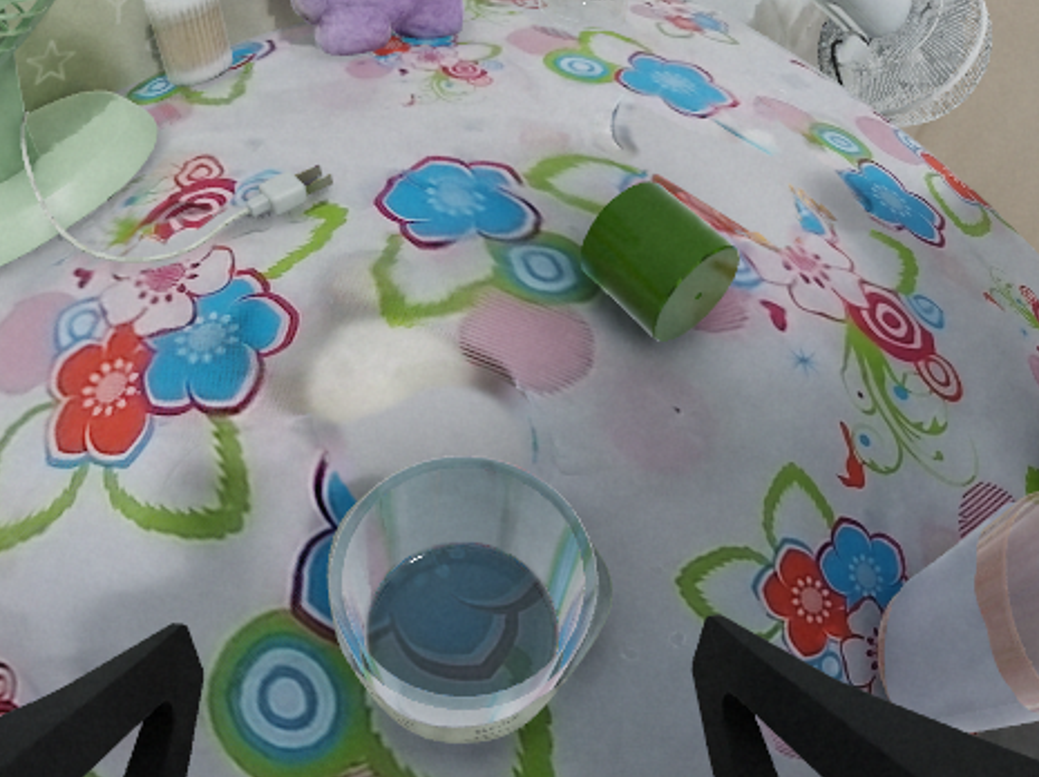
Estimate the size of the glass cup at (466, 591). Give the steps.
Actual span ≈ 6.2 cm
Edge pixels: (358, 678), (571, 507)
Apparent span = √((571 - 358)² + (678 - 507)²) = 273 px
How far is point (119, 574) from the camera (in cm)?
20.1
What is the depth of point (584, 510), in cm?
21.4
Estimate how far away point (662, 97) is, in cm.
36.6
